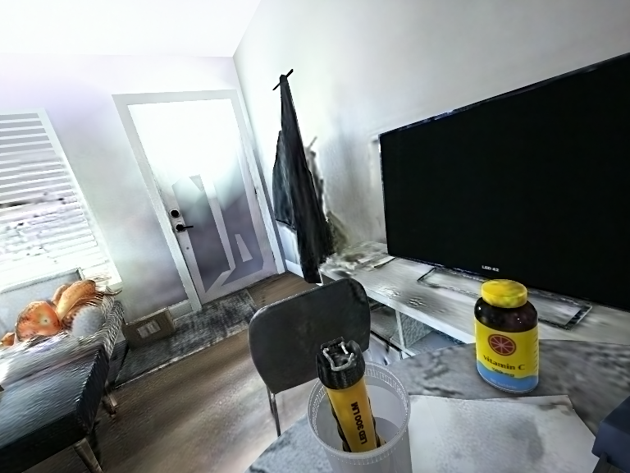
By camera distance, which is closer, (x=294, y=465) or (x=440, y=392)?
(x=294, y=465)

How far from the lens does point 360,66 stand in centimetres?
137.3

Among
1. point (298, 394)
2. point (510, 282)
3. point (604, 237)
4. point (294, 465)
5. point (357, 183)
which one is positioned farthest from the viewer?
point (357, 183)

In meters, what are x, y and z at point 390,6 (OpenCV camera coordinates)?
(0.335, -1.022, 1.139)

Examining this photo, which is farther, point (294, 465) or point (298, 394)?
point (298, 394)

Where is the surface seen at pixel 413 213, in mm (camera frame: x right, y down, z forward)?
(423, -100, 1094)

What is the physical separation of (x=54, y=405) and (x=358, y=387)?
5.084 ft

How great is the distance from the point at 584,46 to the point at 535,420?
38.57 inches

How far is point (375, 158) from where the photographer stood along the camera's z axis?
148.9 centimetres

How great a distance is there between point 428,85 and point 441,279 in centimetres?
83.0

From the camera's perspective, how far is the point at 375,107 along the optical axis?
137.5 centimetres

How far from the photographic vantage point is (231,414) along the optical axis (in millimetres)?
1369

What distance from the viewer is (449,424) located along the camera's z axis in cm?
36.6

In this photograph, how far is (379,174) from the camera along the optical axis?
1500mm

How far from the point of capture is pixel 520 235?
77.3 cm

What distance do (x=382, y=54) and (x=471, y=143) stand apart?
73.1 centimetres

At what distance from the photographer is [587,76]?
0.588 meters
